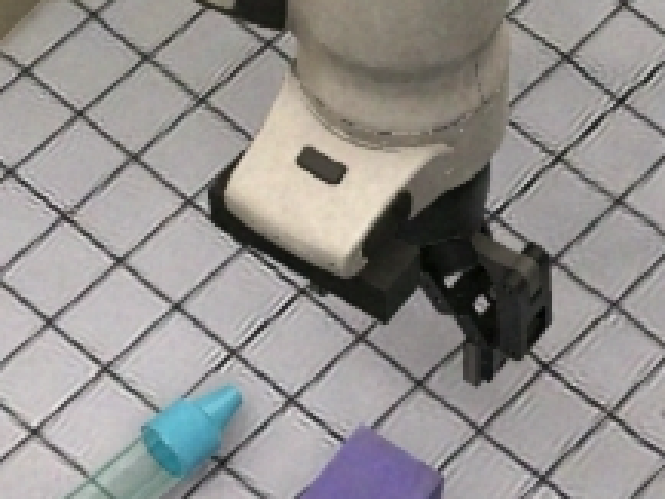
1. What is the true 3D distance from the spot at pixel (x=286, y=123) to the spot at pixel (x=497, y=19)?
0.1 metres.
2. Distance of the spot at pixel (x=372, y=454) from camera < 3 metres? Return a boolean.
True
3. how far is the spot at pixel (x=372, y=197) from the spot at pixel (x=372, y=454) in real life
0.2 metres.
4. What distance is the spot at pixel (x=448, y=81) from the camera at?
1.4 metres.
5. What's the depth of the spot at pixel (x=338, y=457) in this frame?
1.6 metres.
